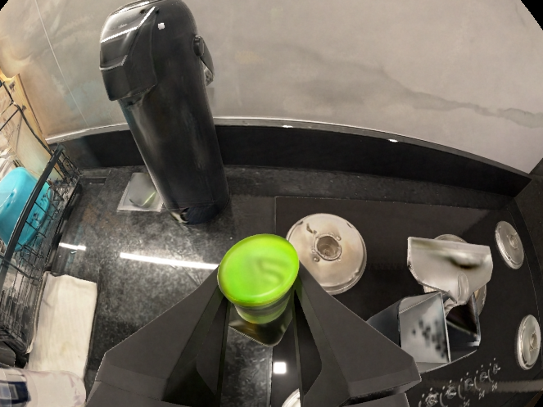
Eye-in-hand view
closer to camera: the black dish rack at (22,220) or the white scraper at (458,269)?
the white scraper
Compared with the plastic bottle at (69,382), is the white folded towel at (59,333) farther from the camera?
yes
What depth does the camera see the black thermos flask at (166,113) at?
7.8 in
Give an estimate of the distance between the spot at (520,203) and the white scraper at (458,269).
24.6 in
The spot at (361,14) and the spot at (280,107): how much farther off is the second one?
5.5 in
depth from camera for the spot at (520,203)
16.3 in
